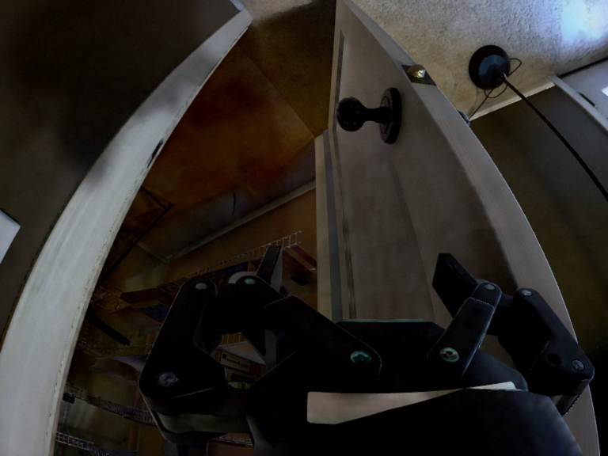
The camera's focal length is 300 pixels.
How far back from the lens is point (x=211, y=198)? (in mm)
1671 mm
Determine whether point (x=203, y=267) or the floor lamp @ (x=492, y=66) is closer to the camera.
The floor lamp @ (x=492, y=66)
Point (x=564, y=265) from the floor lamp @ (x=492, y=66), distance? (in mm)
868 mm
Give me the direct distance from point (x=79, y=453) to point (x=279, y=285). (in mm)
1926 mm
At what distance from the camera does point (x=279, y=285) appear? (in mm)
148 mm
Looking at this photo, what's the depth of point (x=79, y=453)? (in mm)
985 mm
